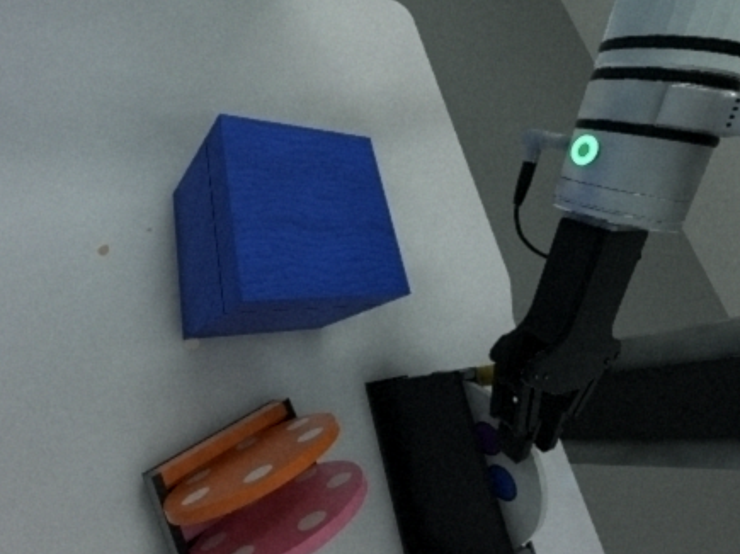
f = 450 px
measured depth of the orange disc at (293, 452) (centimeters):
23.5
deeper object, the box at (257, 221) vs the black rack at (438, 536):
black rack
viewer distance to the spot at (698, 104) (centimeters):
22.0
